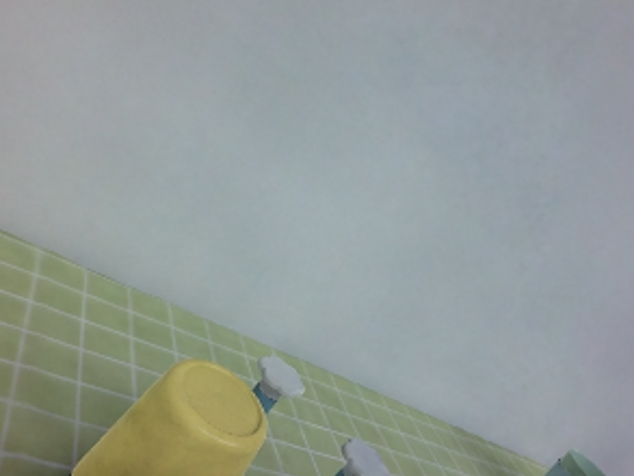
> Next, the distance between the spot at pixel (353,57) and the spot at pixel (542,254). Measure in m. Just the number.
0.36
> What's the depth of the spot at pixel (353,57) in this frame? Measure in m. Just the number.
0.51
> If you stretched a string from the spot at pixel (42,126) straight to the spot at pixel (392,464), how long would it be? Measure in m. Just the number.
0.50
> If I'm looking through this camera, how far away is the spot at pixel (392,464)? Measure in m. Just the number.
0.60
